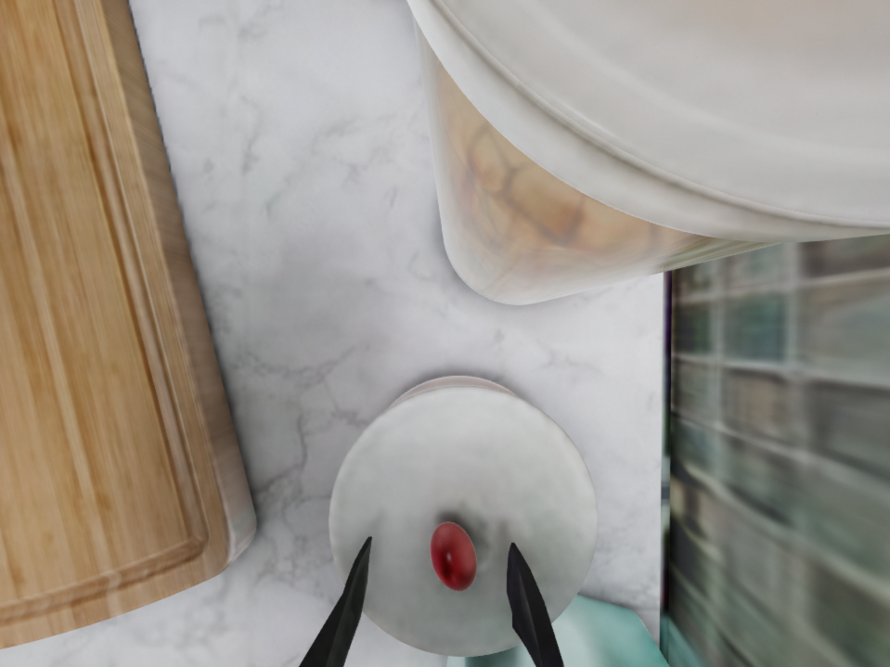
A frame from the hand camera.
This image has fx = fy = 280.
Relative to where the hand is now, is the surface at <8, 338> left or right?
Options: left | right

left

Tell me how much farther the gripper must advance to line up with the surface at <234, 556>.
Options: 4 centimeters | 6 centimeters

6 centimeters

I'm trying to aim at the surface at <348, 35> — tell me the sideways and up/down shift.
Options: 6 centimeters right / 27 centimeters up | 6 centimeters left / 27 centimeters up | 6 centimeters right / 27 centimeters down | 6 centimeters left / 27 centimeters down

6 centimeters left / 27 centimeters up

Where does the surface at <8, 338> lie vertically with respect to the gripper's line of approach, according to the wrist camera?
Options: 8 centimeters down | 8 centimeters up

8 centimeters up

How far sideways must you move the gripper to be aligned with the surface at <234, 556>?
Options: 12 centimeters right | 12 centimeters left

12 centimeters left

